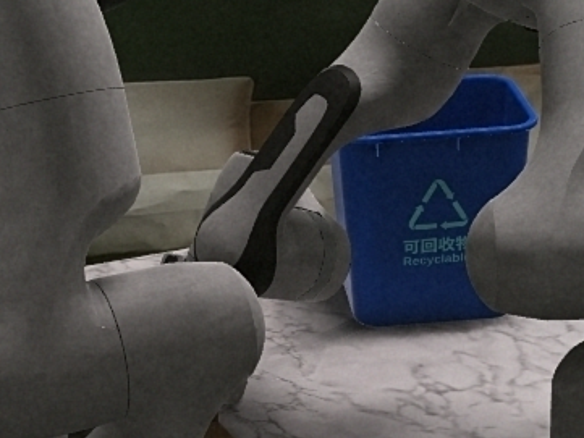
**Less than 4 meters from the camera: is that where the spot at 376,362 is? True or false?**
True

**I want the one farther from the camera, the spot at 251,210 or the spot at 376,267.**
The spot at 376,267

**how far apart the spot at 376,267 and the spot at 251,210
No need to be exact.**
0.4 meters

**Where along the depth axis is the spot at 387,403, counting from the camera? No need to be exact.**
1.9 meters

